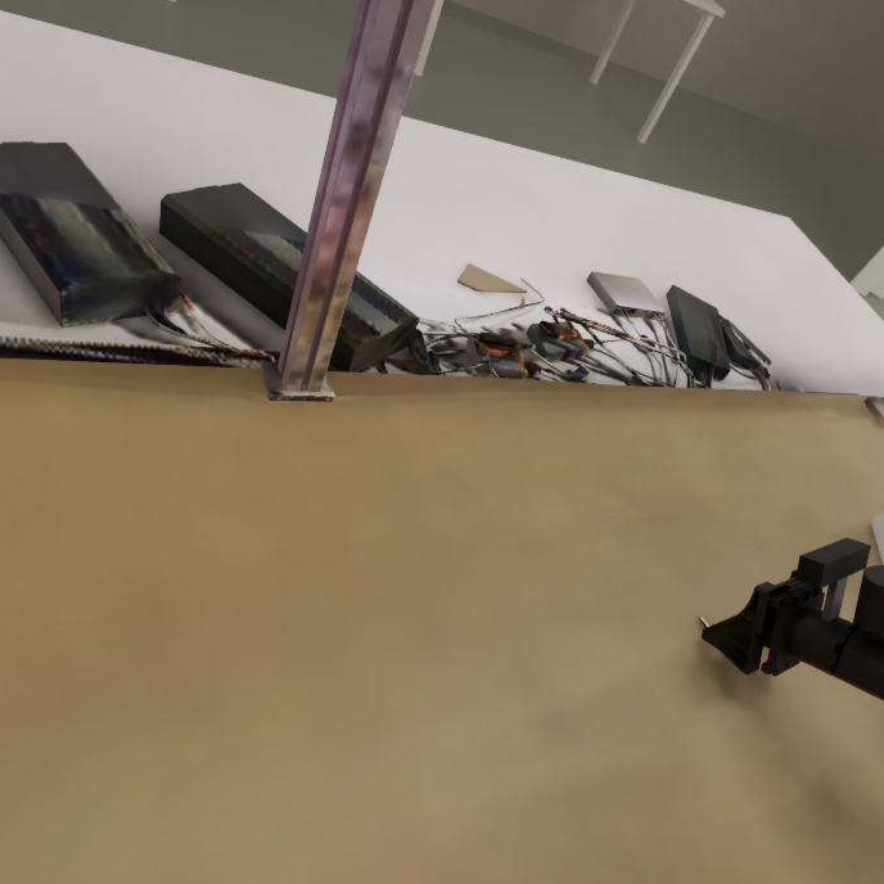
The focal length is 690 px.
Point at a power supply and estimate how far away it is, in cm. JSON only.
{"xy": [75, 237], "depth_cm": 73.1}
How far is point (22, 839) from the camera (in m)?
0.445
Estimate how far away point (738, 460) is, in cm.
107.5
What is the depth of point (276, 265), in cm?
84.3
